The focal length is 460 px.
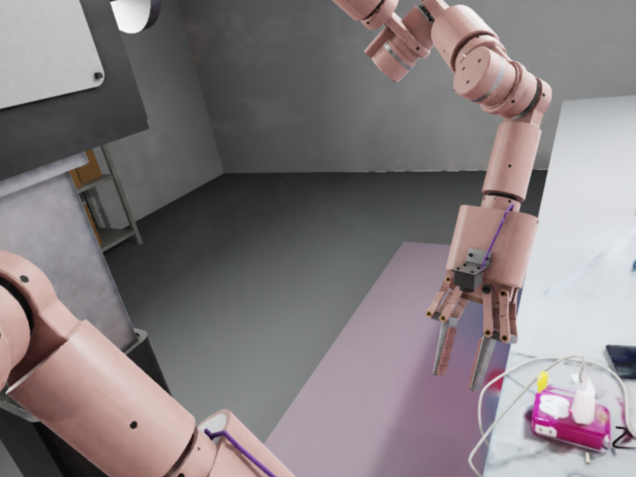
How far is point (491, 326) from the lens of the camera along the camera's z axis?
49.8cm

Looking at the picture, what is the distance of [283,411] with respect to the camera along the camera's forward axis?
1.60 m

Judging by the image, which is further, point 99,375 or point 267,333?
point 267,333

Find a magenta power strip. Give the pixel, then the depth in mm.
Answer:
(554, 415), 656 mm

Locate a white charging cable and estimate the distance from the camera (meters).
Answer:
[543, 381], 0.622 meters

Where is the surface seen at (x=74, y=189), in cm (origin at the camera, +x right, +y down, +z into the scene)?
(-24.0, -4.9, 44.8)

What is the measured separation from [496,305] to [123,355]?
15.98 inches

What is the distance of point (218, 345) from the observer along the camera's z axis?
6.610 feet

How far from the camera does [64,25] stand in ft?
1.30

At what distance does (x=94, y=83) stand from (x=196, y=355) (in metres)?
1.71

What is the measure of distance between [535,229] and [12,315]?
1.587ft

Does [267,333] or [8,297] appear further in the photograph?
[267,333]

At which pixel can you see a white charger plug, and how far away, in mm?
[586,395], 611 mm

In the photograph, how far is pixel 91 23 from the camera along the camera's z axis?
42.1cm

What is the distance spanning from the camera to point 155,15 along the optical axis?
1.694 ft

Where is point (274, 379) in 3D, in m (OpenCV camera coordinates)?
(-0.165, 0.538, 1.757)

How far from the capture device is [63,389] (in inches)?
8.68

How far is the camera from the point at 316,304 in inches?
85.39

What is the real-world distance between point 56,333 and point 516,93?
48.7 cm

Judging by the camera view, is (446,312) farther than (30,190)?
Yes
